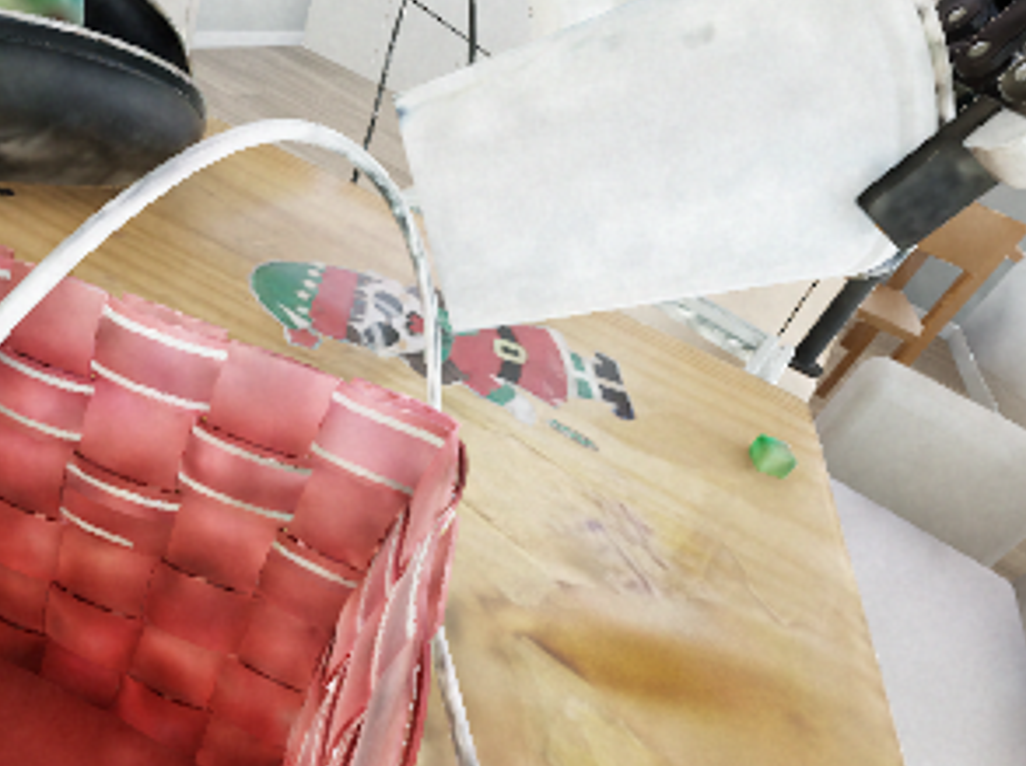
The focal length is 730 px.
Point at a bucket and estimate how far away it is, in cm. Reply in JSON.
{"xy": [758, 155], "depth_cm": 19.7}
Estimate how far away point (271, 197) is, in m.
0.352
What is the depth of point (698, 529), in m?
0.252
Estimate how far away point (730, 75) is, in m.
0.195
